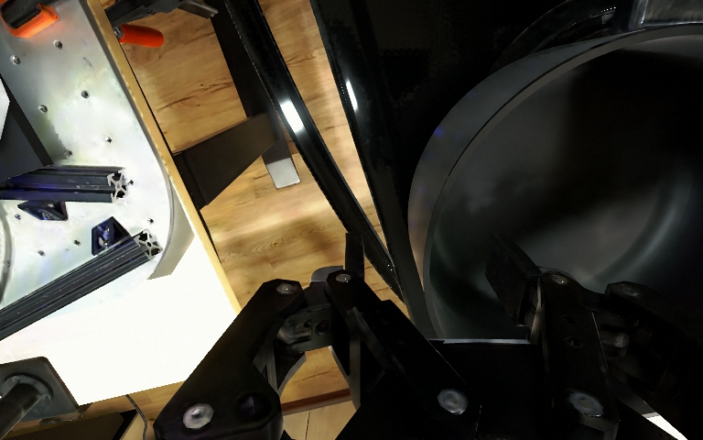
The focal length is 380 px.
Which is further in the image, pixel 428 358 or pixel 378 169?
pixel 378 169

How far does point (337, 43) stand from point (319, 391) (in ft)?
4.943

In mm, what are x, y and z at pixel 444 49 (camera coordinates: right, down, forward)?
(54, -100, 222)

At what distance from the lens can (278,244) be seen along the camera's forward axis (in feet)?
4.155

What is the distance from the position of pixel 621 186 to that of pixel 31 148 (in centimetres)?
43.6

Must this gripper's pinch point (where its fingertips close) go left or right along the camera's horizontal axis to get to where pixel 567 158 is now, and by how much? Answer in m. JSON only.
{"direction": "right", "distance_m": 0.101}

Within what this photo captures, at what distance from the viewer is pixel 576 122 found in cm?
22.4

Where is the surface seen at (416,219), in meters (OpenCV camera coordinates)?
(0.033, 0.000, 0.191)

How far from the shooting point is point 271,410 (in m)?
0.075

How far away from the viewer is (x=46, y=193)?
32.6 centimetres

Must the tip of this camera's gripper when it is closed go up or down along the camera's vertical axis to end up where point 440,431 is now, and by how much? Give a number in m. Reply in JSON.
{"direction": "down", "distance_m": 0.025}

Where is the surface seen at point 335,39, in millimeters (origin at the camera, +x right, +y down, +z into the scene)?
(-9, -101, 213)

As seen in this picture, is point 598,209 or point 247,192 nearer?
point 598,209

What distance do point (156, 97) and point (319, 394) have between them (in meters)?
1.207

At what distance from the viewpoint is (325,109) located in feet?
3.625

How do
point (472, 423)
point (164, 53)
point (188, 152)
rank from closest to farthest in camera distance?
1. point (472, 423)
2. point (188, 152)
3. point (164, 53)

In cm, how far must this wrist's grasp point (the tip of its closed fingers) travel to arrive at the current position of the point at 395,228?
8.3

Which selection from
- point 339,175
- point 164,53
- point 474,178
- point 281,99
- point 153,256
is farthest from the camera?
point 164,53

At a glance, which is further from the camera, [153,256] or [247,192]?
[247,192]

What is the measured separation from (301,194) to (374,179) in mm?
975

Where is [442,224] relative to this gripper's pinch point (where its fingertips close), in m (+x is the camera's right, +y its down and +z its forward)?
(0.028, -0.010, 0.077)

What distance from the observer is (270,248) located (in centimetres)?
127.3

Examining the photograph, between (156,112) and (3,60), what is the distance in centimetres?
87.6

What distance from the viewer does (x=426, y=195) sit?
0.583 feet

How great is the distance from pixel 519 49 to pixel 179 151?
1.406 ft

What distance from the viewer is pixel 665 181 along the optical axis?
0.236 meters

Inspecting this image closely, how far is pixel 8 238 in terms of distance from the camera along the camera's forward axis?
1.212 ft
